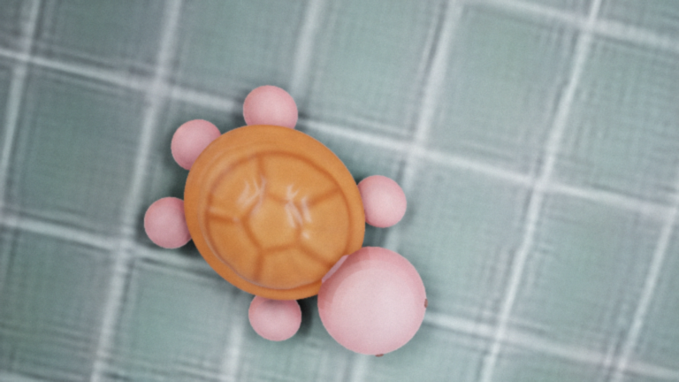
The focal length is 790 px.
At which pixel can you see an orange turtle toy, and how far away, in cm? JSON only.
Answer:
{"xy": [232, 212], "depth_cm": 20.6}

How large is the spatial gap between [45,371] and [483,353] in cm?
13.3

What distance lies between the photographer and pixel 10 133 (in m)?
0.23

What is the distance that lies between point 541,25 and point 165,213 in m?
0.12

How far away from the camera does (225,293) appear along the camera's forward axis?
0.23 meters

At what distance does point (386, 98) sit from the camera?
228 millimetres

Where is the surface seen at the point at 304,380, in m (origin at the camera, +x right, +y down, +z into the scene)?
(-0.011, 0.058, 0.239)

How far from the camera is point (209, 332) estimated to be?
0.24 m

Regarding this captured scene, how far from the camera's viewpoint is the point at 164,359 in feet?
0.78

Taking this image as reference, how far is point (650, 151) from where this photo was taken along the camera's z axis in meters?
0.23

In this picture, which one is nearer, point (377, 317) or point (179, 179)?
point (377, 317)

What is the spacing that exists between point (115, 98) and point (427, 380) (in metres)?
0.12

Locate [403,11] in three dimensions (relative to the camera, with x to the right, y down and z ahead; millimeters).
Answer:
(18, -51, 225)

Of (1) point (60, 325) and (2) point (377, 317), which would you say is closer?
(2) point (377, 317)

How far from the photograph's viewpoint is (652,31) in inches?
8.93

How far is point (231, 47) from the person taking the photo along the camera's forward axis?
0.740 feet
